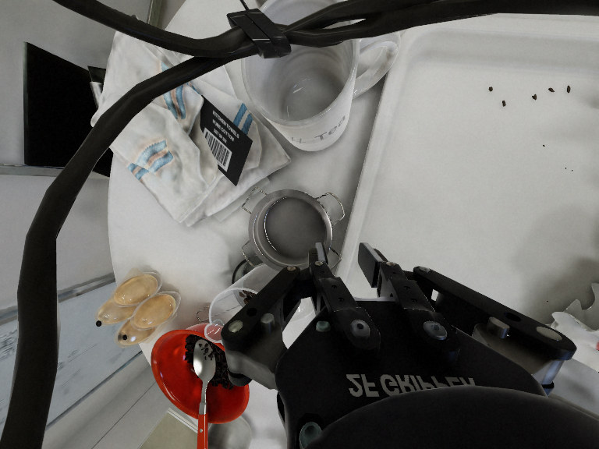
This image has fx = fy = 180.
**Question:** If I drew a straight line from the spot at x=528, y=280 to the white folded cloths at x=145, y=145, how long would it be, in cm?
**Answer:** It's about 44.5 cm.

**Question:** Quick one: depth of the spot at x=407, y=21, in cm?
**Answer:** It's about 6.9 cm away.

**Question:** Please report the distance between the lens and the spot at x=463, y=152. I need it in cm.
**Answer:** The camera is 18.5 cm from the spot at x=463, y=152.

